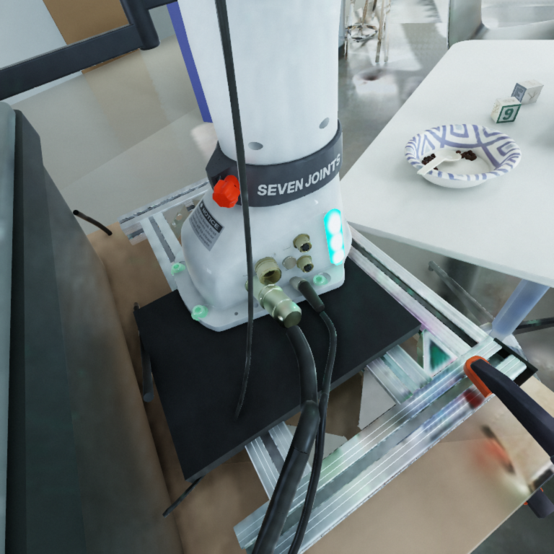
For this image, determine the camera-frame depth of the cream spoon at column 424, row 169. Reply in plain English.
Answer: The distance from the camera to the cream spoon at column 424, row 169 is 42.9 centimetres.
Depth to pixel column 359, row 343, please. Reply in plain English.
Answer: The picture puts pixel column 359, row 343 at a depth of 29.5 centimetres.
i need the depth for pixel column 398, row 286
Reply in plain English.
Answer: Pixel column 398, row 286 is at a depth of 34.5 centimetres.
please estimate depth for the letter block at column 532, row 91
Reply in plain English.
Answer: The estimated depth of the letter block at column 532, row 91 from the camera is 55.7 centimetres.
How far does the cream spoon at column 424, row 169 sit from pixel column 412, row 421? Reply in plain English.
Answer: Pixel column 412, row 421 and the cream spoon at column 424, row 169 sit about 32.6 centimetres from each other.
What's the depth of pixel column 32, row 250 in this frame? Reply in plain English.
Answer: Judging by eye, pixel column 32, row 250 is 20.0 centimetres from the camera.
